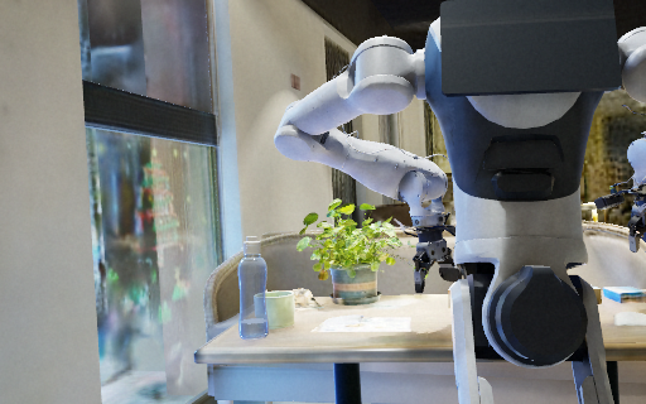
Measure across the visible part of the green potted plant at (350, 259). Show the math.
True size ≈ 23.6 cm
Opposite edges: (347, 218), (353, 299)
Size in the image = √((353 − 347)² + (299 − 218)²) = 81 px
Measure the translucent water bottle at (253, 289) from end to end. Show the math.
True size ≈ 19.4 cm
Opposite edges: (253, 255), (253, 339)
Size in the image = 339 − 255 = 84 px
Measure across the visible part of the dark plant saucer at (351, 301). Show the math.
True size ≈ 13.9 cm
Opposite edges: (331, 299), (379, 298)
Size in the image = √((379 − 331)² + (299 − 298)²) = 48 px
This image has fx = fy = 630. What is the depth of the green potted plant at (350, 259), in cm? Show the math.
Distance = focal length × true size ÷ size in the image = 630 × 23.6 ÷ 81 = 183.6 cm
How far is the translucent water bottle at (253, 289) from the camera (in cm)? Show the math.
Distance = focal length × true size ÷ size in the image = 630 × 19.4 ÷ 84 = 145.5 cm
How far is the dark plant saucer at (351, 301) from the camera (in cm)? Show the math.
Distance = focal length × true size ÷ size in the image = 630 × 13.9 ÷ 48 = 182.4 cm
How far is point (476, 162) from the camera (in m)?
1.102
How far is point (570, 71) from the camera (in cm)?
98.7
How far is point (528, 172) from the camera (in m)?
1.071
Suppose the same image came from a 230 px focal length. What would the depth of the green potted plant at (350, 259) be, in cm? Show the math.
Distance = focal length × true size ÷ size in the image = 230 × 23.6 ÷ 81 = 67.0 cm
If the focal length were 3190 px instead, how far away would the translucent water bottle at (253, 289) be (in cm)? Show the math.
Distance = focal length × true size ÷ size in the image = 3190 × 19.4 ÷ 84 = 736.7 cm
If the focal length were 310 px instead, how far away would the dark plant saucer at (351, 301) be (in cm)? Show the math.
Distance = focal length × true size ÷ size in the image = 310 × 13.9 ÷ 48 = 89.8 cm
